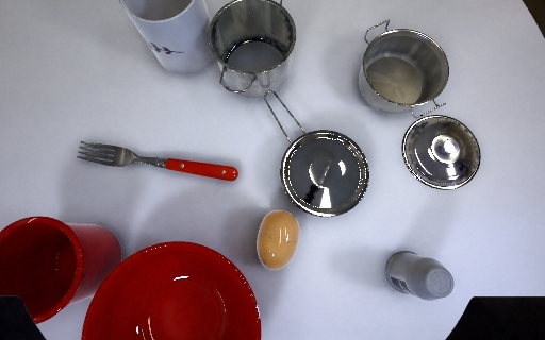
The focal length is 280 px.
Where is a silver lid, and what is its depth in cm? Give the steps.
Position in the image: (436, 142)
Opposite edges: (404, 133), (477, 170)
Apparent size = √((477 − 404)² + (170 − 133)²) = 82 px
True size ≈ 9.6 cm
Depth = focal length × true size ÷ apparent size = 280 × 9.6 ÷ 82 = 32.8 cm
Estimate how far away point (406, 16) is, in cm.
39.0
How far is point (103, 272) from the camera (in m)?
0.290
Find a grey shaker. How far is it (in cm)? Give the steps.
Position in the image: (405, 276)
Opposite edges: (385, 265), (453, 287)
Apparent size = √((453 − 385)² + (287 − 265)²) = 71 px
True size ≈ 7.5 cm
Depth = focal length × true size ÷ apparent size = 280 × 7.5 ÷ 71 = 29.6 cm
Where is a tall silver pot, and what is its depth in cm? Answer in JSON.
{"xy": [265, 35], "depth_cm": 37.6}
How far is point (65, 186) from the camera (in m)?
0.346
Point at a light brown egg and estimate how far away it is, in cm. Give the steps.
Position in the image: (271, 257)
Opposite edges: (256, 249), (292, 257)
Apparent size = √((292 − 256)² + (257 − 249)²) = 37 px
True size ≈ 3.8 cm
Depth = focal length × true size ÷ apparent size = 280 × 3.8 ÷ 37 = 28.8 cm
